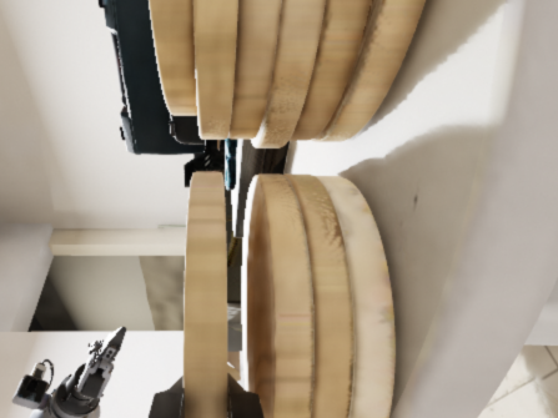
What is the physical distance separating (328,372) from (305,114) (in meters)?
0.140

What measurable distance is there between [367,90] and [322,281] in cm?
9.7

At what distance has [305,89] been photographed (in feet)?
0.692

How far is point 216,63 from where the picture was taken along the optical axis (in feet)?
0.622

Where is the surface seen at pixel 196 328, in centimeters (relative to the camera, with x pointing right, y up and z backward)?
(-3.6, -5.2, -15.5)

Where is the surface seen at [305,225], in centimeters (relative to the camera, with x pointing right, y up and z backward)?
(1.2, -1.0, -21.3)

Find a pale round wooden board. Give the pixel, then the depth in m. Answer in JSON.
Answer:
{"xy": [381, 318], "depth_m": 0.191}

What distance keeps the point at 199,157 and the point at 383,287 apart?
1.965ft

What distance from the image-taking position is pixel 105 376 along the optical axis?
0.492 meters

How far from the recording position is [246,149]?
0.439m

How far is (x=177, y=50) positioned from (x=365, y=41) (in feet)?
0.282

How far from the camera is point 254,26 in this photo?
0.185m

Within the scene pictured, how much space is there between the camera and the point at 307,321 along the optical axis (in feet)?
0.607

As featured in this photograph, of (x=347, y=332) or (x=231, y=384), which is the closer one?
(x=231, y=384)

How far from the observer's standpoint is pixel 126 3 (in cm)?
61.6

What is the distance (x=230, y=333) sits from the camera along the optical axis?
64.6cm

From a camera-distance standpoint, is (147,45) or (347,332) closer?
(347,332)

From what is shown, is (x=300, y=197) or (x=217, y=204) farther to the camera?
(x=300, y=197)
